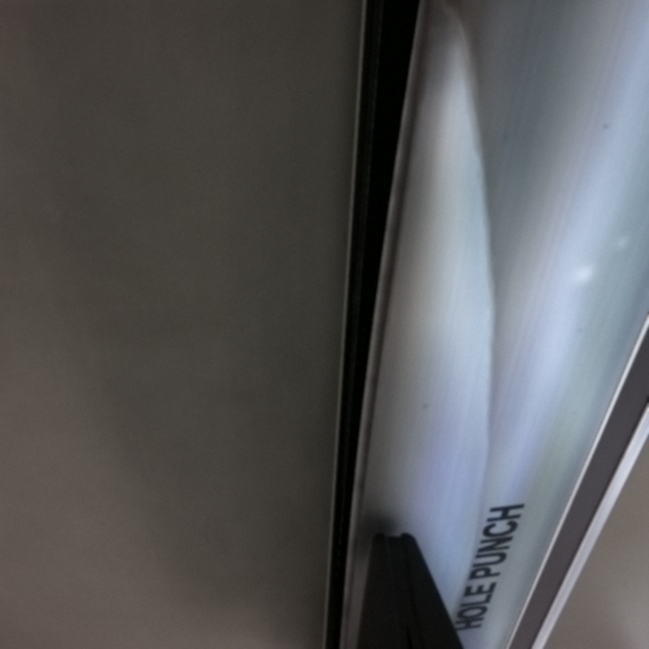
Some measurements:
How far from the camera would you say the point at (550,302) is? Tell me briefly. 6.6 centimeters from the camera.
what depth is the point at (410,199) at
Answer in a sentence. The camera is 5.7 centimeters from the point at (410,199).
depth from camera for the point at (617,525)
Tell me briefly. Looks like 15.8 centimeters.
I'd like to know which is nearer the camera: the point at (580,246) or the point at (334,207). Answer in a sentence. That would be the point at (580,246).
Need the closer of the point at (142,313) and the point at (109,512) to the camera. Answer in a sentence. The closer one is the point at (142,313).
